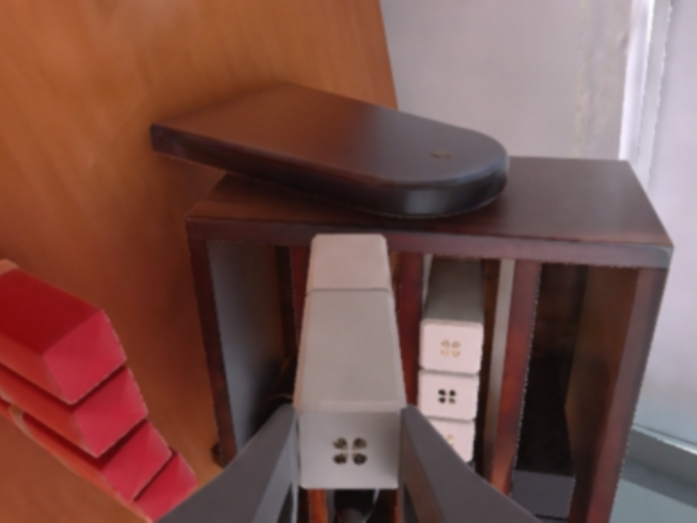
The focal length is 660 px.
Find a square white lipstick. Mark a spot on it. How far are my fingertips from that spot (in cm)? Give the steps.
Where the fingertips would meet: at (348, 431), depth ≈ 12.9 cm
Square white lipstick: at (349, 253), depth ≈ 17.9 cm
Ahead = object depth − fingertip depth = 17.9 − 12.9 = 5.0 cm
Right of the fingertips ≈ 0.0 cm
Down from the fingertips ≈ -3.5 cm
Straight-line distance = √(ahead² + right² + down²) = √(5.0² + 0.0² + (-3.5)²) = 6.1 cm
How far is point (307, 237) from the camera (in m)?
0.223
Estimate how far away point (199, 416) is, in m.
0.347
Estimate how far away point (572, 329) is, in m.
0.306
